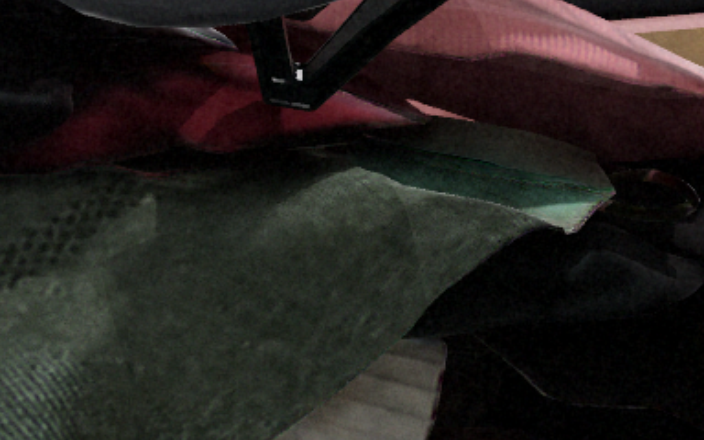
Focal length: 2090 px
> Between the point at (274, 356) and the point at (459, 255), how far is it, in cm? Leave out the unit.
5.5
> What's the range from the camera to the point at (35, 290), in cm? Leave out the unit.
53.5
> If I'm looking through this camera, how far away is the point at (514, 400), in cm? Leave out the unit.
67.1
> How much farther from the viewer is the point at (413, 74) than the point at (459, 255), in cm? Leave out the unit.
11.0
> How much distance separates the camera from the point at (274, 356), in cm? Leave out the unit.
53.2
